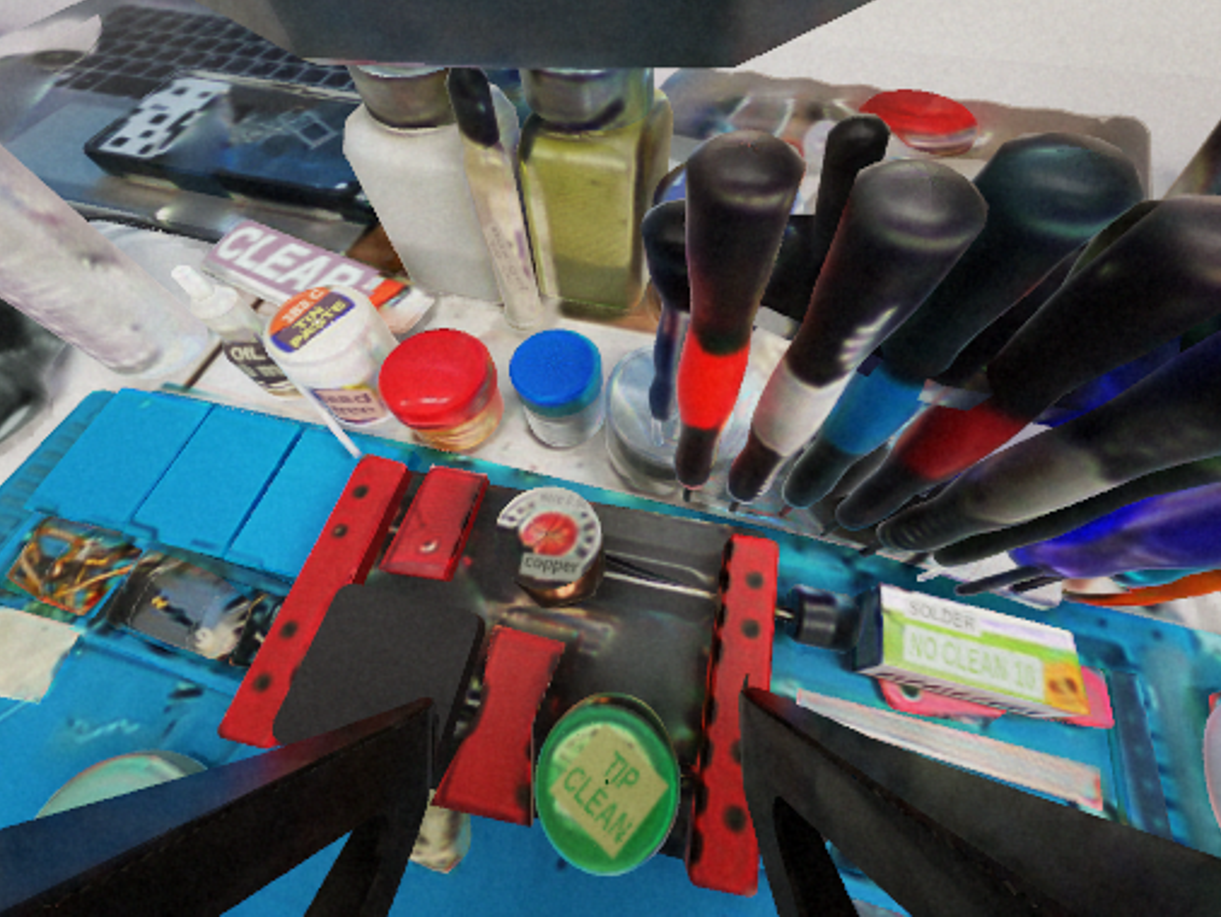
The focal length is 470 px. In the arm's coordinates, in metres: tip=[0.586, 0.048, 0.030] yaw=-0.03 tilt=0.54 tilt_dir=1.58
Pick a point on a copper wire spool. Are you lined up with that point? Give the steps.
Copper wire spool: at (568, 570)
Going straight down, the gripper lands at: (595, 721)
Offset right in the picture ≈ -0.007 m
Offset up in the picture ≈ 0.031 m
Picture right, in the arm's axes = (cos(yaw), sin(yaw)) = (cos(-0.03), sin(-0.03)) = (1.000, -0.030)
Picture up, in the arm's axes = (-sin(yaw), cos(yaw)) = (0.030, 1.000)
Move = offset right * picture right + offset up * picture up = -0.007 * (1.000, -0.030) + 0.031 * (0.030, 1.000) = (-0.006, 0.031) m
Goal = tip + move = (0.586, 0.048) + (-0.006, 0.031) = (0.580, 0.079) m
Length of the move = sqrt((-0.006)^2 + 0.031^2) = 0.032 m
Lined up (within 0.02 m)? 0.032 >= 0.02, so no
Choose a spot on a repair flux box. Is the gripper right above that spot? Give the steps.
Repair flux box: at (930, 662)
Going straight down, the gripper lands at: (595, 721)
Offset right in the picture ≈ 0.084 m
Offset up in the picture ≈ 0.012 m
Picture right, in the arm's axes = (cos(yaw), sin(yaw)) = (cos(-0.03), sin(-0.03)) = (1.000, -0.030)
Picture up, in the arm's axes = (-sin(yaw), cos(yaw)) = (0.030, 1.000)
Move = offset right * picture right + offset up * picture up = 0.084 * (1.000, -0.030) + 0.012 * (0.030, 1.000) = (0.084, 0.009) m
Goal = tip + move = (0.586, 0.048) + (0.084, 0.009) = (0.670, 0.057) m
Length of the move = sqrt(0.084^2 + 0.009^2) = 0.084 m
Lined up (within 0.02 m)? 0.084 >= 0.02, so no
